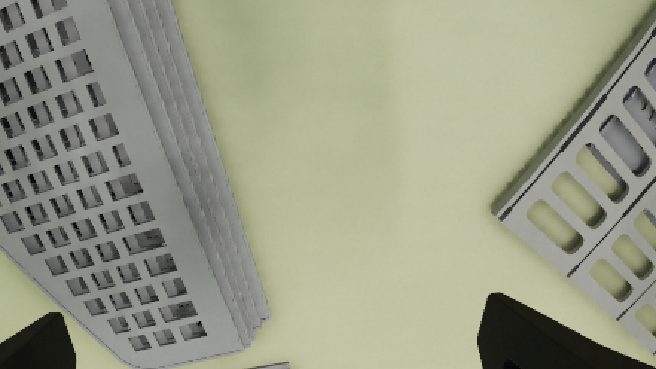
Whether the spot at x=180, y=109 is to the gripper's right. Return a boolean.
false
Distance, please: fingertips to the spot at x=524, y=183. [cm] Round it.
The spot at x=524, y=183 is 24 centimeters away.
